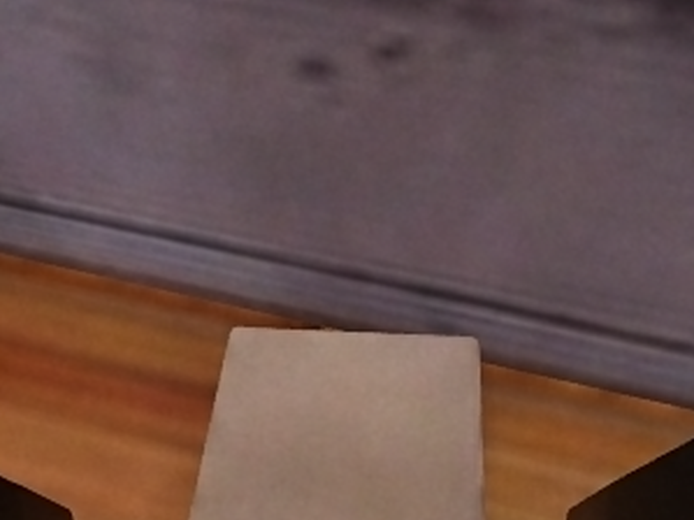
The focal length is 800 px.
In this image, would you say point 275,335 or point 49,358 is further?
point 49,358

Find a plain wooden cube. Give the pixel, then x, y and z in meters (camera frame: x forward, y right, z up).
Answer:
[365,467], at (0.079, 0.002, -0.021)

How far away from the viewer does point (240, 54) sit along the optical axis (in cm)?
10.2

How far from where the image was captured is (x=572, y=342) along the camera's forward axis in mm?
126

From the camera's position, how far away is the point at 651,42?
0.09 meters

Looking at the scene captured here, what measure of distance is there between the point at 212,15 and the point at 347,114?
21 mm

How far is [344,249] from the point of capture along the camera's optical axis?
12.5cm

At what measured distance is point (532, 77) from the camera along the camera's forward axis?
0.09 meters

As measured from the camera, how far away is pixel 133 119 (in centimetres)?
11.7

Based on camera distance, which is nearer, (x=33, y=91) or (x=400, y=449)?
(x=400, y=449)

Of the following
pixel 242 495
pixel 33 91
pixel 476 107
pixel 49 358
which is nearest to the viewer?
pixel 242 495

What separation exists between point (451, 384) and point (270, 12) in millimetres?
48

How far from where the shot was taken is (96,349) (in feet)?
0.46

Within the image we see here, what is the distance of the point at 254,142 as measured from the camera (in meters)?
0.11

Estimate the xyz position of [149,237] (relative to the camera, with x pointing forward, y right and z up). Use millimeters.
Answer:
(138, -34, 4)

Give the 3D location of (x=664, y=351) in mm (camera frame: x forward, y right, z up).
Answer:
(122, 48, -14)

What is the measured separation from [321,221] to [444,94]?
0.106ft
